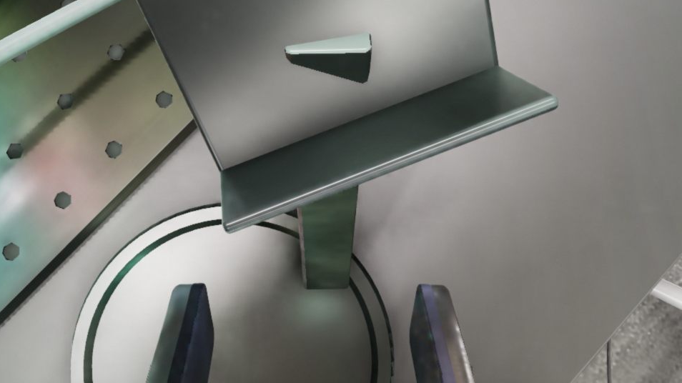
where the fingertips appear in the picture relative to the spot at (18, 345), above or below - Above
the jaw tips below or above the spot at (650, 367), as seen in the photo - Above
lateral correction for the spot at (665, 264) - Right by 0.13 m
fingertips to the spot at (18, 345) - 0.13 m
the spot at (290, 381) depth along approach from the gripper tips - 0.02 m
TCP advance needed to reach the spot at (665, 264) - 0.05 m
